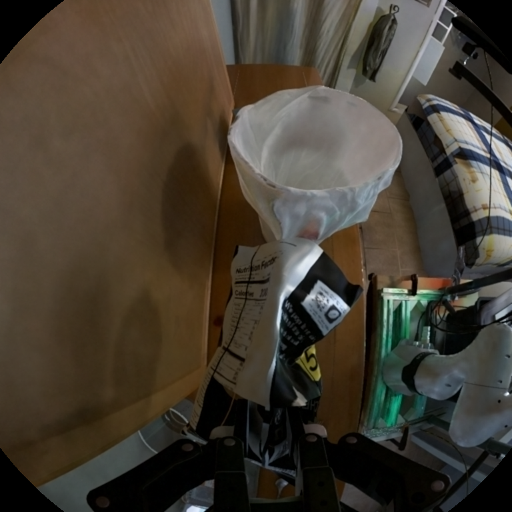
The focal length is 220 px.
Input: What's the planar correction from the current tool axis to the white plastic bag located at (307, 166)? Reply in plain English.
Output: Just 9.9 centimetres right and 29.3 centimetres up.
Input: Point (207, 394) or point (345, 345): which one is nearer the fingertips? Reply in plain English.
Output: Point (207, 394) is nearer.
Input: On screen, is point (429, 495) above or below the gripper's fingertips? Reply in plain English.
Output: Point (429, 495) appears below the gripper's fingertips in the image.
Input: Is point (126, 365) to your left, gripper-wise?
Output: Yep
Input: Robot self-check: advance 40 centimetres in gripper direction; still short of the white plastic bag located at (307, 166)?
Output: Nope
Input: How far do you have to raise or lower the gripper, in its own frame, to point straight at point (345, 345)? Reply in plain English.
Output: In the gripper's frame, the vertical correction needed to align with point (345, 345) is 10.3 centimetres down.
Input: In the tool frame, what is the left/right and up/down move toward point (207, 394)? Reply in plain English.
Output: It's 4.6 centimetres left and 1.1 centimetres down in the gripper's frame.
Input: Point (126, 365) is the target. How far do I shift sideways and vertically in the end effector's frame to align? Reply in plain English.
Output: Move 15.0 centimetres left and 1.9 centimetres down.
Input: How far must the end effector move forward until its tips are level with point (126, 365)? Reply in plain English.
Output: 7.6 centimetres.
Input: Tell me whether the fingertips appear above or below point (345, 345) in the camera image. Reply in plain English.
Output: The fingertips appear below point (345, 345) in the camera image.
